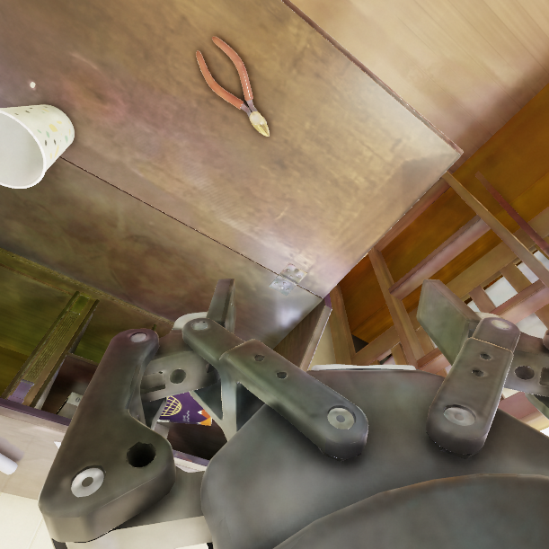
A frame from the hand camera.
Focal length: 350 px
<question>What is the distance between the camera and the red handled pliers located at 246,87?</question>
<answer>17.7 inches</answer>
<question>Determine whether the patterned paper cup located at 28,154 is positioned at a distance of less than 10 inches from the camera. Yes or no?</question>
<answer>no</answer>
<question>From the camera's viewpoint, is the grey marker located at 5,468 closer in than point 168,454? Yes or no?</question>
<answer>no</answer>
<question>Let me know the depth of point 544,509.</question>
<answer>1.5 inches</answer>
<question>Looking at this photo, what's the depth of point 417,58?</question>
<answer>44.1 inches</answer>
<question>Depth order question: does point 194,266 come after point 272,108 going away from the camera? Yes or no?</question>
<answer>yes</answer>
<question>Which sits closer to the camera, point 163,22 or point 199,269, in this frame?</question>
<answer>point 163,22</answer>
